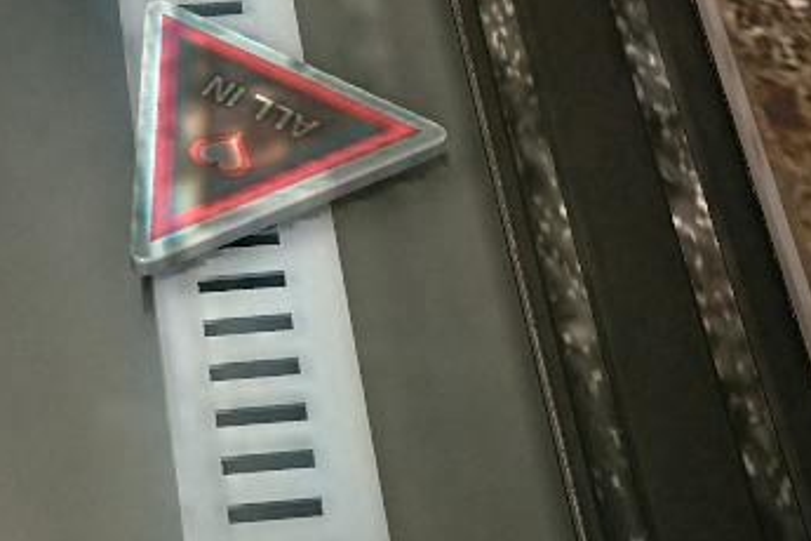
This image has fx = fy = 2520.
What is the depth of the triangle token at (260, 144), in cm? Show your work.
Physical size ≈ 6.3 cm
Opposite edges: (136, 136), (437, 156)
Size in pixels = √((437 − 136)² + (156 − 136)²) = 302 px
Depth = focal length × physical size / size in pixels = 2520 × 6.3 / 302 = 52.6 cm
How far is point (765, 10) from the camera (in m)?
0.568
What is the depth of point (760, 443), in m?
0.495
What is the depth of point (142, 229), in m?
0.512
